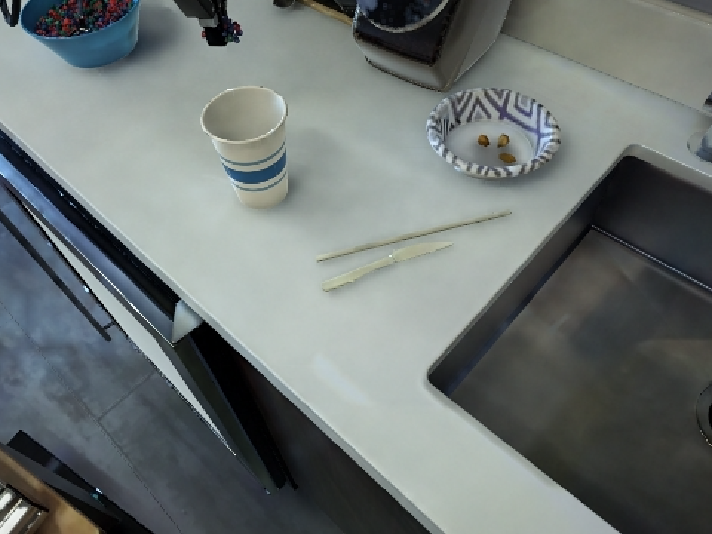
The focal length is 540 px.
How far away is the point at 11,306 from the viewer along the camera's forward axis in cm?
157.5

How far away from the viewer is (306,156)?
0.662m

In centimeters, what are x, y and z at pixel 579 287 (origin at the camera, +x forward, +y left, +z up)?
(72.9, -29.5, -2.6)

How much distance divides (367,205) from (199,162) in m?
0.223

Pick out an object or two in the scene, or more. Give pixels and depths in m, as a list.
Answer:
- beige knife (389, 260): 0.563 m
- patterned paper bowl (447, 123): 0.663 m
- blue bowl (117, 34): 0.751 m
- paper cup (241, 125): 0.593 m

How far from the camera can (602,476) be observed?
1.951 ft

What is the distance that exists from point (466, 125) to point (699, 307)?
378 millimetres

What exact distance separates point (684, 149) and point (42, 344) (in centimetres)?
158.1

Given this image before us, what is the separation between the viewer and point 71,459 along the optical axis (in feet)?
4.296

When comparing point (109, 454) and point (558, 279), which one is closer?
point (558, 279)

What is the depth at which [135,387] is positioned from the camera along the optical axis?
1414 mm

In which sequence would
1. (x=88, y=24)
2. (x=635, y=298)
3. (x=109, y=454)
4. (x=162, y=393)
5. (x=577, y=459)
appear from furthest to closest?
(x=162, y=393) → (x=109, y=454) → (x=88, y=24) → (x=635, y=298) → (x=577, y=459)

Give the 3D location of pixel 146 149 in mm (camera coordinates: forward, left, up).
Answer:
(680, 272, 152)

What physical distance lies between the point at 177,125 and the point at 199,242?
0.209 m

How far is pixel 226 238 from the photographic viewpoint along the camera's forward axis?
0.592 meters

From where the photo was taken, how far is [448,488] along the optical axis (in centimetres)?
43.6

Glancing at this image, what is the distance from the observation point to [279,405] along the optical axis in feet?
2.116

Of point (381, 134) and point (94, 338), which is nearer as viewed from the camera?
point (381, 134)
